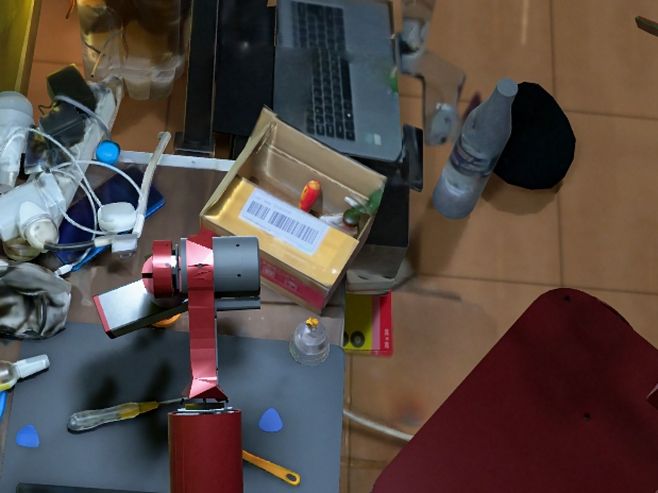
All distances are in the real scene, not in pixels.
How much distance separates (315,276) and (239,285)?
0.338 m

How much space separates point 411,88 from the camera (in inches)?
104.80

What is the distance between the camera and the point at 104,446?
1.565 metres

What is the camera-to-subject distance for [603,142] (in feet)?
8.741

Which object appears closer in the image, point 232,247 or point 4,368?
point 232,247

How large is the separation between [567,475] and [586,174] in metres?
0.805

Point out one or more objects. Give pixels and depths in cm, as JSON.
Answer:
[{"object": "crumpled grey rag", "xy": [32, 306], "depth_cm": 159.3}, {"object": "black charger", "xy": [66, 134], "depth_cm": 165.0}]

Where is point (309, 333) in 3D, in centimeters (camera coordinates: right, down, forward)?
(-2.3, 10.5, 158.1)

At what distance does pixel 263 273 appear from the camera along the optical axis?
5.389 ft

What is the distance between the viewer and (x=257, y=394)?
1.614m

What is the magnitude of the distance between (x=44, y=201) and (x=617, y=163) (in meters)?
1.423

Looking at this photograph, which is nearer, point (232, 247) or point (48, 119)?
point (232, 247)

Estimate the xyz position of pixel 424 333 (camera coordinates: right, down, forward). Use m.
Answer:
(0.179, 0.162, 2.447)

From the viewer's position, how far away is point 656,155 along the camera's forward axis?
2.667 metres

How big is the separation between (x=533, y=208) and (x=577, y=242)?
0.109 metres

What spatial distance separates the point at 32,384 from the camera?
5.197ft

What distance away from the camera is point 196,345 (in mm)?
1243

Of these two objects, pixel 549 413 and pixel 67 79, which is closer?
pixel 67 79
